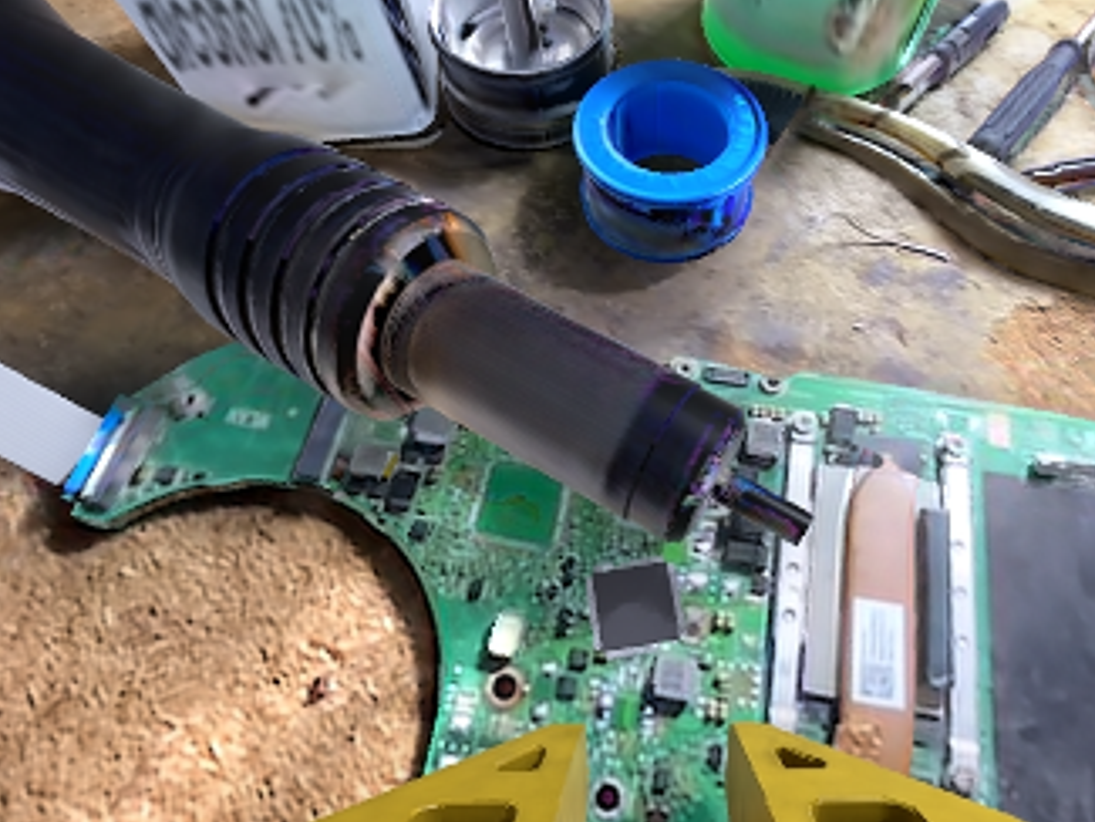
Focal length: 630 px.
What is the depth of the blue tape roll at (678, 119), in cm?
13.5
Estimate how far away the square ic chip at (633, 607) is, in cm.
10.3
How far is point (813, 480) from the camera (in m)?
0.114
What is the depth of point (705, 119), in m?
0.139
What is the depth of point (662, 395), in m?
0.088
